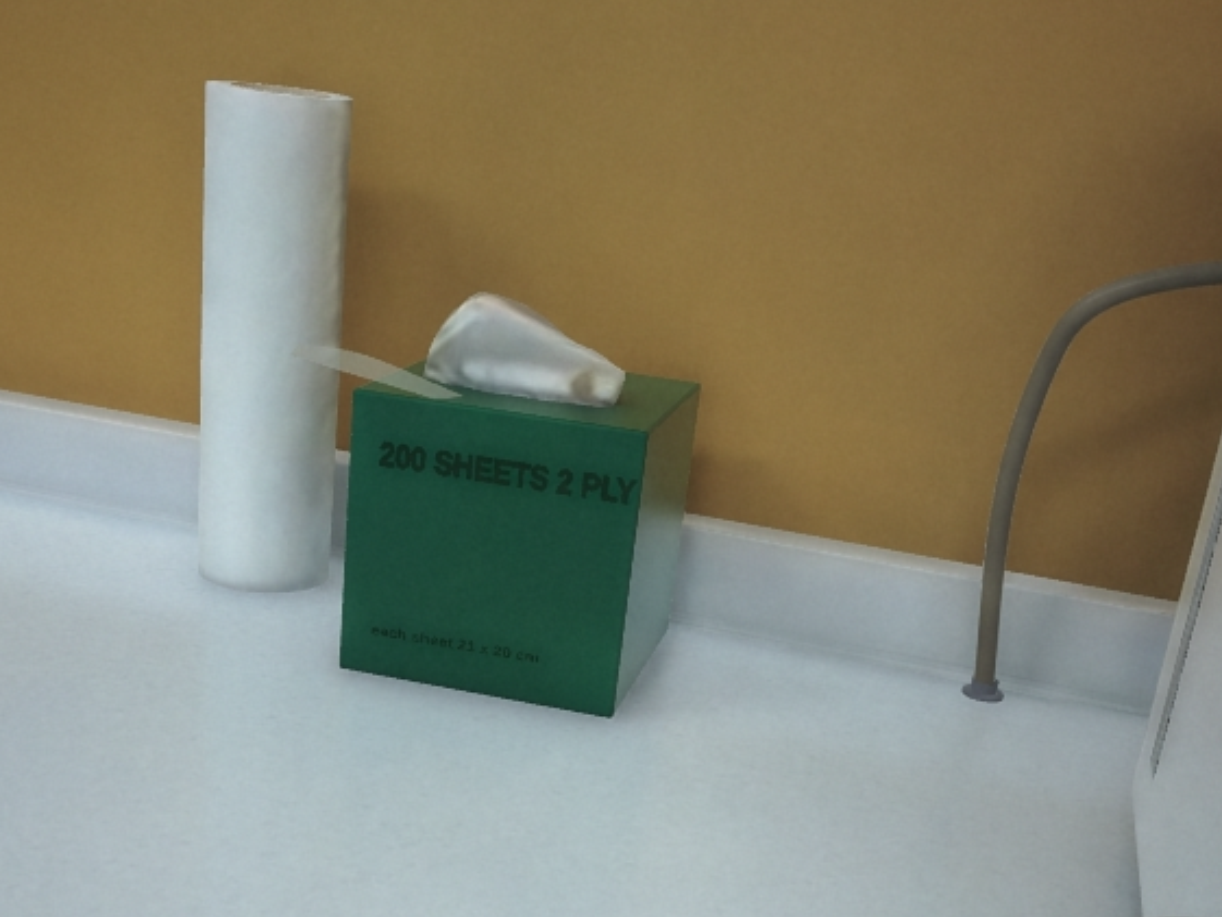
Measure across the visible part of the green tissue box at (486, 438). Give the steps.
Actual span ≈ 15.5 cm
Opposite edges: (453, 688), (506, 298)
Span in pixels = √((506 − 453)² + (688 − 298)²) = 394 px
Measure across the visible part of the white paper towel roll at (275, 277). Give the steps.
Actual span ≈ 21.6 cm
Opposite edges: (270, 592), (279, 85)
Span in pixels = √((279 − 270)² + (592 − 85)²) = 507 px
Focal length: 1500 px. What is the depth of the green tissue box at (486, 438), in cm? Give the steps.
Depth = focal length × actual span / span in pixels = 1500 × 15.5 / 394 = 59.0 cm
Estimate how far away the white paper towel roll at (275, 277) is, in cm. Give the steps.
Depth = focal length × actual span / span in pixels = 1500 × 21.6 / 507 = 63.9 cm
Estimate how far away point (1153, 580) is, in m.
0.664
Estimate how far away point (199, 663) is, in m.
0.600
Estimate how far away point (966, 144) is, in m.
0.624
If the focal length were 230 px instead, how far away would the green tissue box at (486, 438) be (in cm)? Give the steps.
Depth = focal length × actual span / span in pixels = 230 × 15.5 / 394 = 9.0 cm
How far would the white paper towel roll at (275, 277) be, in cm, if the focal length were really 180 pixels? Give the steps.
Depth = focal length × actual span / span in pixels = 180 × 21.6 / 507 = 7.7 cm
